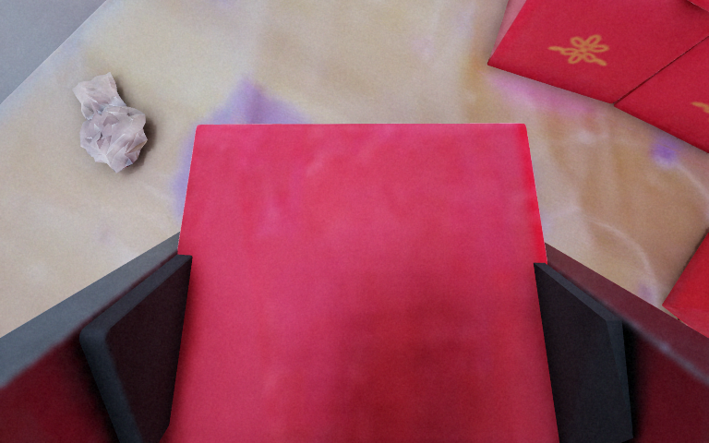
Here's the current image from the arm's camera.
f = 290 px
Camera-wise, the point at (630,366) or the crumpled wrapper seen at (111,139), which is closer? Answer in a sentence.
Pretty sure it's the point at (630,366).
If I'm looking through this camera, how far away is the point at (61,89) in centimetres? Answer in a sentence.
That's 16.2 cm.
If you measured from the camera, would the point at (635,281) or the point at (659,441) be closer? Answer in a sentence.
The point at (659,441) is closest.
In terms of depth, which comes first from the camera: the point at (458,75) or the point at (521,22)? Answer in a sentence.
It's the point at (521,22).
